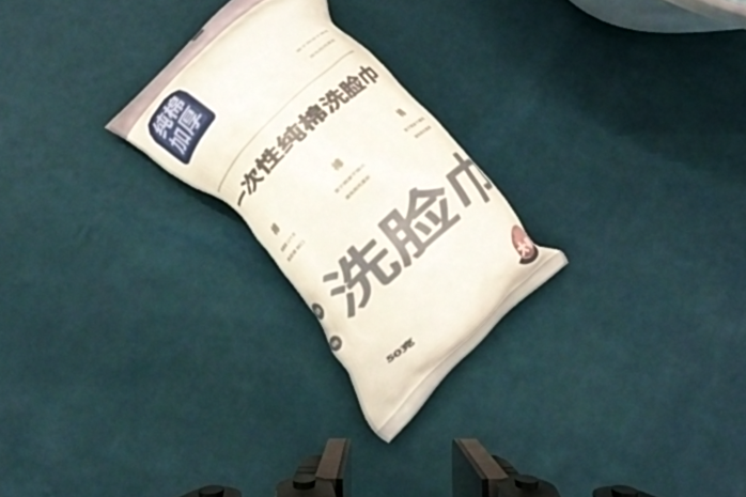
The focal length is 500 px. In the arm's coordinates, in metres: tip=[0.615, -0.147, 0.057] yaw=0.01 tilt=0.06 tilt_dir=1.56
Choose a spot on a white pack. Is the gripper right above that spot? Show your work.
White pack: at (465, 259)
Spot straight below the gripper: (392, 433)
Gap right in the image ≈ 0.028 m
Gap up in the image ≈ 0.071 m
Image right, in the arm's axes = (cos(yaw), sin(yaw)) = (cos(0.01), sin(0.01)) = (1.000, 0.010)
Image up, in the arm's axes = (-sin(yaw), cos(yaw)) = (-0.010, 1.000)
Move = gap right × image right + gap up × image up = 0.028 × (1.000, 0.010) + 0.071 × (-0.010, 1.000) = (0.027, 0.071) m
Goal = tip + move = (0.615, -0.147) + (0.027, 0.071) = (0.642, -0.076) m
Length of the move = √(0.027² + 0.071²) = 0.076 m
Lined up (within 0.02 m)? 0.076 ≥ 0.02, so no
